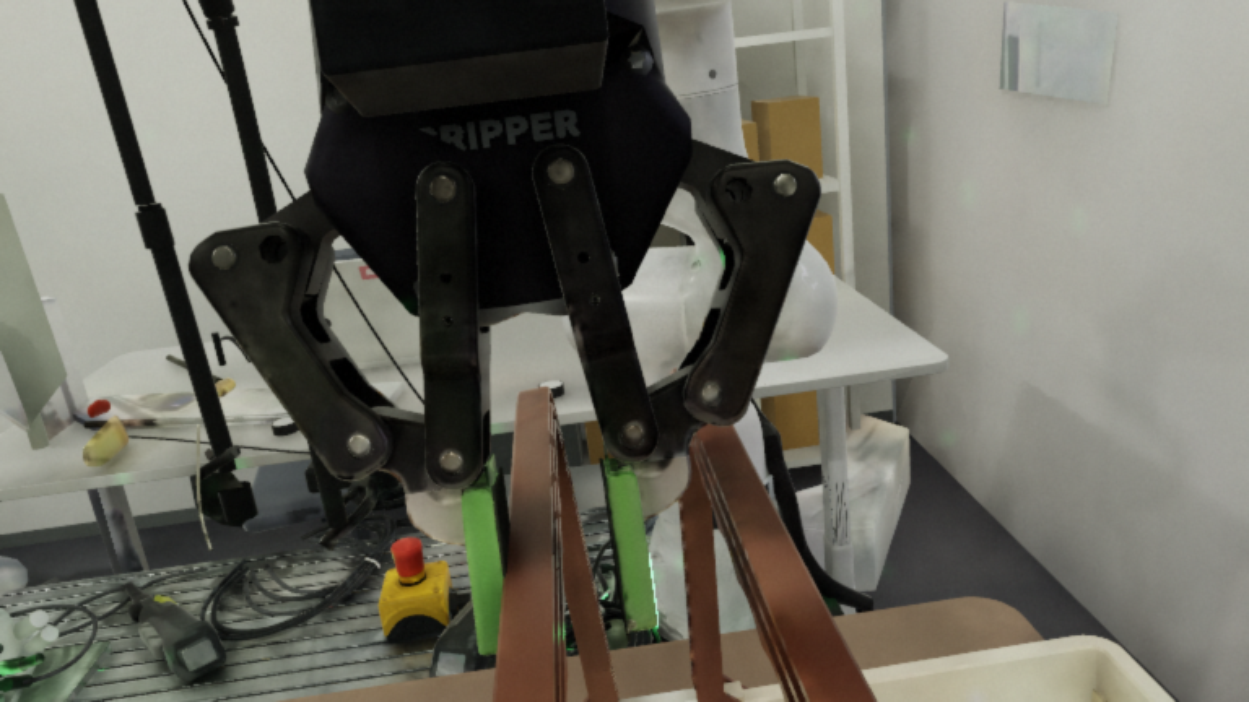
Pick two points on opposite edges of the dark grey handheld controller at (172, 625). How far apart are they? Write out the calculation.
True size ~ 5.8 cm
Endpoints: (151, 651), (185, 611)
Size in the image = sqrt((185 - 151)**2 + (651 - 611)**2) = 52 px
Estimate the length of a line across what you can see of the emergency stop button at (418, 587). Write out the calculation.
True size ~ 10.1 cm
Endpoints: (383, 630), (441, 560)
Size in the image = sqrt((441 - 383)**2 + (630 - 560)**2) = 91 px
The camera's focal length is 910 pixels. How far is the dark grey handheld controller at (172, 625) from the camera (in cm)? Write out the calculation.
Distance from the camera = focal length * true size / size in the image = 910 * 5.8 / 52 = 101.5 cm
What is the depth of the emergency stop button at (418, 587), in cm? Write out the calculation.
Distance from the camera = focal length * true size / size in the image = 910 * 10.1 / 91 = 101.0 cm
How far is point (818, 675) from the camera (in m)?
0.156
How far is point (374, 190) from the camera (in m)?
0.192
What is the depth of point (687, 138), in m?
0.197
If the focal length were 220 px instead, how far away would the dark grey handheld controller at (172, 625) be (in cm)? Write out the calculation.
Distance from the camera = focal length * true size / size in the image = 220 * 5.8 / 52 = 24.5 cm
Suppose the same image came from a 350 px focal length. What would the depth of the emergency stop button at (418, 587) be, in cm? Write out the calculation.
Distance from the camera = focal length * true size / size in the image = 350 * 10.1 / 91 = 38.8 cm
